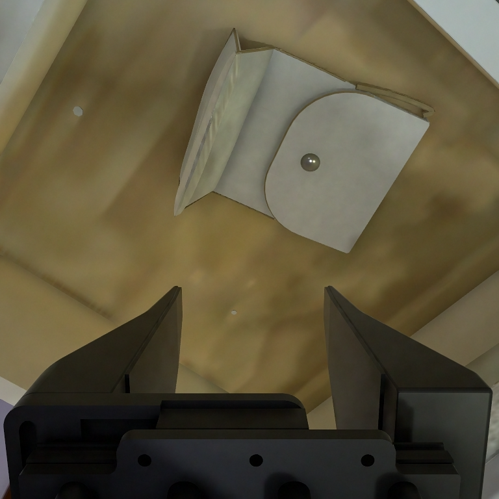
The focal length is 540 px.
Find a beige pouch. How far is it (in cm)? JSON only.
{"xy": [238, 149], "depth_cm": 31.0}
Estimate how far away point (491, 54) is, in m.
0.197
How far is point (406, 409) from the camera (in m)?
0.114
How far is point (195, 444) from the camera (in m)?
0.096
